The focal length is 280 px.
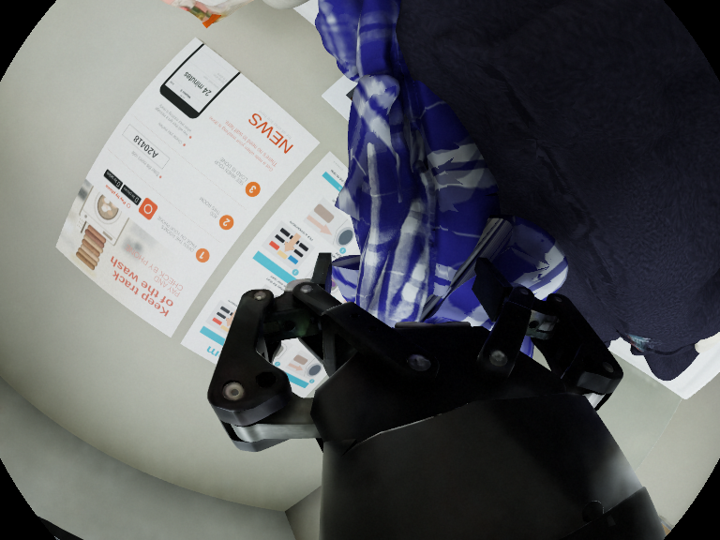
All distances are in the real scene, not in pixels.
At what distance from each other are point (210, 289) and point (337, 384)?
633 mm

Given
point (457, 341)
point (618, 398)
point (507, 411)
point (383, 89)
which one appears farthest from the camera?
point (618, 398)

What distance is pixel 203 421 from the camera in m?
0.698

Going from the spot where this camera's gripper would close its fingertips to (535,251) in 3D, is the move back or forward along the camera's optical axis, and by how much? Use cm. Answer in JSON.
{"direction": "back", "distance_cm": 3.3}

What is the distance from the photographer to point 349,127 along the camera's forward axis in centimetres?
16.3

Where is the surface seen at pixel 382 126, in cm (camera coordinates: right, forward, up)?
(1.3, 14.0, 7.9)

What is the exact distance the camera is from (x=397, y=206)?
0.157 meters

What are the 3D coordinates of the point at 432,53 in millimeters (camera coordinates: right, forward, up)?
(38, 111, 112)

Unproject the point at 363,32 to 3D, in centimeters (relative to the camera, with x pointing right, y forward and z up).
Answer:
(0.2, 12.4, 14.1)

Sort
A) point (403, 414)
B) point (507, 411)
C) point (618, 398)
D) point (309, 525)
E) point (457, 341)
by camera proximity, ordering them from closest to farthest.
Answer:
point (507, 411)
point (403, 414)
point (457, 341)
point (618, 398)
point (309, 525)

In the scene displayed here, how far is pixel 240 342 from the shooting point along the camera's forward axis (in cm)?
8.1

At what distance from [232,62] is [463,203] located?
0.618 m

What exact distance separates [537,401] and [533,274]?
12.6cm

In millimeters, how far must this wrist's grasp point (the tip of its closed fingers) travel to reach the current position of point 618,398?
893

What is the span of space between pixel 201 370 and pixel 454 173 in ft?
2.546

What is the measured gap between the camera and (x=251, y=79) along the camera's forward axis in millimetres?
485

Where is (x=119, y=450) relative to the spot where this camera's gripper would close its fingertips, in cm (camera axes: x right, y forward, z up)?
(-92.5, 43.8, -68.0)

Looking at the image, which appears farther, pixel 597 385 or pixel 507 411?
pixel 597 385

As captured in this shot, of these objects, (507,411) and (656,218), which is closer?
(507,411)

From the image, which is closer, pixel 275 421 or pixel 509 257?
pixel 275 421

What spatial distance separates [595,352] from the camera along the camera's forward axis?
7.6 centimetres

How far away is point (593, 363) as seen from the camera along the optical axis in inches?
2.85

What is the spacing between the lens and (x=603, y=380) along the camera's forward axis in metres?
0.067

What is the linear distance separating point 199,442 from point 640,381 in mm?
1418

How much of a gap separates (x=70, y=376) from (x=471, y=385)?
106.6 cm

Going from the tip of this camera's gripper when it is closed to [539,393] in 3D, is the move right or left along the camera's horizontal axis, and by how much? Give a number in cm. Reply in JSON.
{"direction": "right", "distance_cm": 2.9}

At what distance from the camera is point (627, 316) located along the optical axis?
13.3cm
